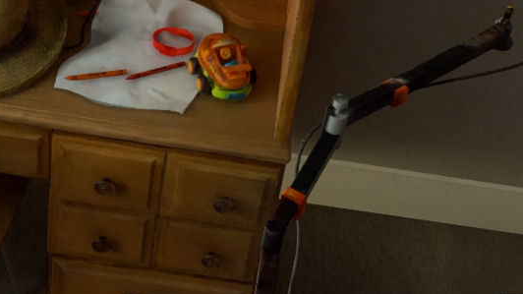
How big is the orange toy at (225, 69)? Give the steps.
Real span ≈ 10.2 cm
Opposite edges: (197, 51), (251, 87)
Apparent span = √((251 - 197)² + (87 - 51)²) = 65 px
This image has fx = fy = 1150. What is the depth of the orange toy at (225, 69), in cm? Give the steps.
Depth = focal length · real span / apparent span = 1150 · 10.2 / 65 = 180.5 cm
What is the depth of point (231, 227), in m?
1.888
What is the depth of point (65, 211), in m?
1.867
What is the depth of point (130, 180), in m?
1.795
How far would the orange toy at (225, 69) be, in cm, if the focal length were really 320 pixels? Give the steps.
Depth = focal length · real span / apparent span = 320 · 10.2 / 65 = 50.2 cm
